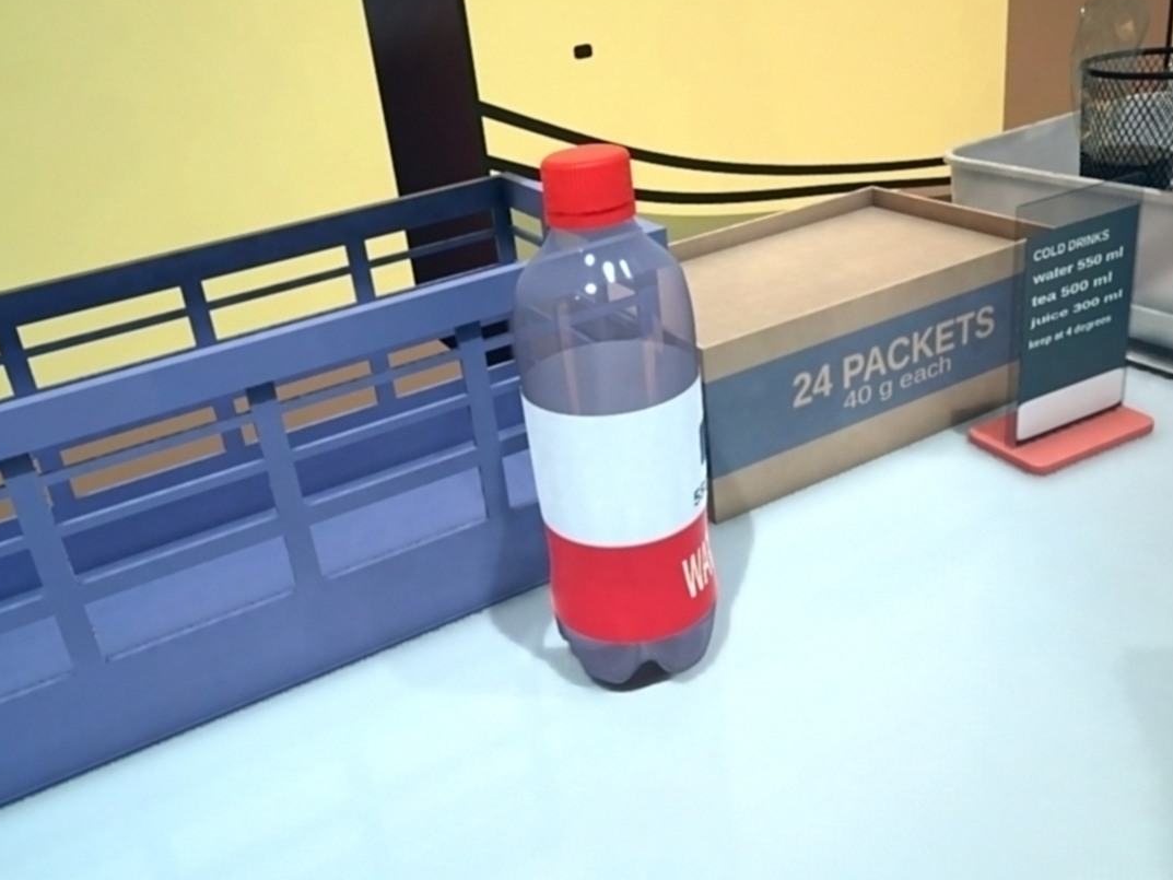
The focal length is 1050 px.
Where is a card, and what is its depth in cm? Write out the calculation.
Position in the image: (1071, 372)
Opposite edges: (1053, 195), (1062, 467)
Span in pixels = sqrt((1062 - 1053)^2 + (467 - 195)^2) = 272 px
Actual span: about 12.9 cm
Depth = focal length * actual span / span in pixels = 1050 * 12.9 / 272 = 49.8 cm
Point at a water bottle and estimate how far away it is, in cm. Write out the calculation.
Position in the image: (630, 472)
Opposite edges: (532, 460), (703, 442)
Span in pixels = sqrt((703 - 532)^2 + (460 - 442)^2) = 172 px
Actual span: about 6.0 cm
Depth = focal length * actual span / span in pixels = 1050 * 6.0 / 172 = 36.6 cm
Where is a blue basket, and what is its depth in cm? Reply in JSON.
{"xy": [184, 566], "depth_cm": 38.5}
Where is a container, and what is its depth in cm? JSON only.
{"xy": [1157, 352], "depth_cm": 59.8}
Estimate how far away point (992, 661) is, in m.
0.388
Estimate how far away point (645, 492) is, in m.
0.356
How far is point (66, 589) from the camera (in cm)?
36.8
